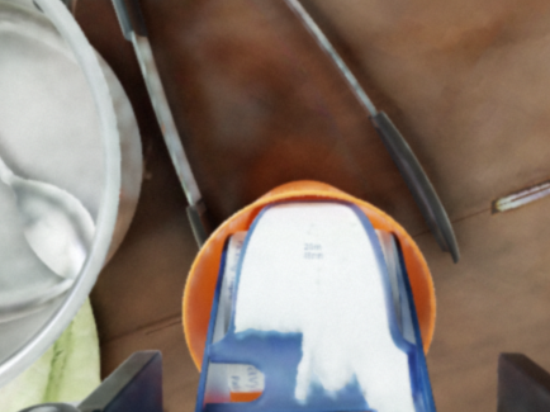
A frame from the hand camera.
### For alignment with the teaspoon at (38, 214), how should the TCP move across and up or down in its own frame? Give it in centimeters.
Left 12.0 cm / up 3.9 cm.

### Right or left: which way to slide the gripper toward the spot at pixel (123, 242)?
Left.

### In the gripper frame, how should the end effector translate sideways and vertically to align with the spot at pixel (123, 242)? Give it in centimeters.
Left 9.2 cm / up 2.5 cm.

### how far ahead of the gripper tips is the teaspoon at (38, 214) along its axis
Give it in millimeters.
72 mm.

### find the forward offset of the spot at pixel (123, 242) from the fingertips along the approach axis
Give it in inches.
3.7 in.

